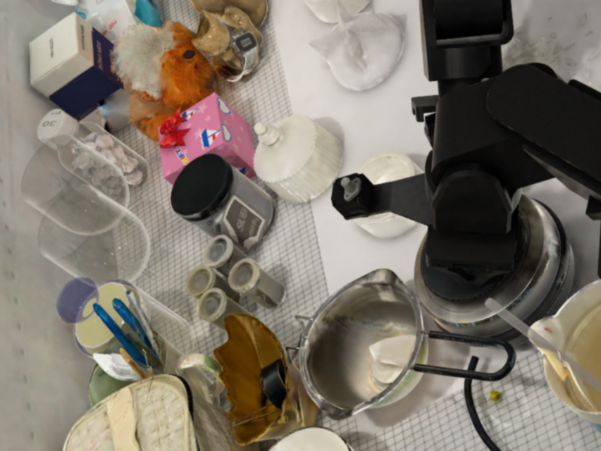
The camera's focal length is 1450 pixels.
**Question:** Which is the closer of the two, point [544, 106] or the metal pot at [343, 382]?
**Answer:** Point [544, 106].

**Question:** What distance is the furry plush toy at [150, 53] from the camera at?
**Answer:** 5.1 feet.

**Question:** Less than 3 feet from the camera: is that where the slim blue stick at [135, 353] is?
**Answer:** No.

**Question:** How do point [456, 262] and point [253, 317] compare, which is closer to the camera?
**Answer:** Point [456, 262].

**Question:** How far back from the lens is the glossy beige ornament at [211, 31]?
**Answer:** 5.1 feet.

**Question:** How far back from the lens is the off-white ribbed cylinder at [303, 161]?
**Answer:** 4.6 feet.

